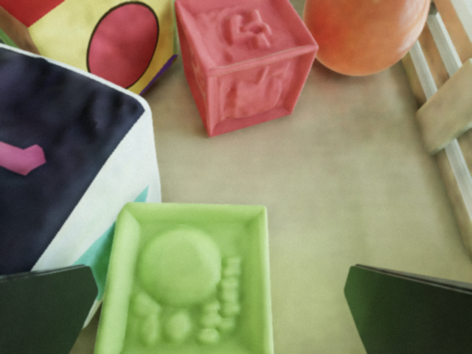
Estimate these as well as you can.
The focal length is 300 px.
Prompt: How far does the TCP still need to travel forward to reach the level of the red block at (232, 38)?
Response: Something like 10.2 cm.

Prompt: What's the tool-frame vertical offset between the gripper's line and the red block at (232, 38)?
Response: Should be 5.3 cm up.

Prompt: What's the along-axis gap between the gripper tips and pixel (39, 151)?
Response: Approximately 1.7 cm.

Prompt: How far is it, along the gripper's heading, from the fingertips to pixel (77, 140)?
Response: 2.2 cm more.

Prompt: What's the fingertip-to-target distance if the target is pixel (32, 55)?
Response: I estimate 9.6 cm.

